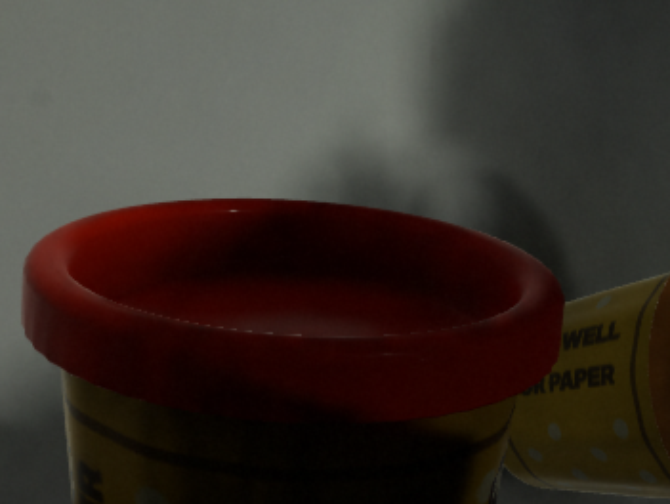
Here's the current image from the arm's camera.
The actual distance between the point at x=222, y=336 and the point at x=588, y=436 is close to 15.5 centimetres.
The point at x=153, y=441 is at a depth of 11.4 centimetres.
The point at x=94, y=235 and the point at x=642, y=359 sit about 13.0 centimetres from each other.
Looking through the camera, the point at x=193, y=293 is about 14.0 centimetres away.
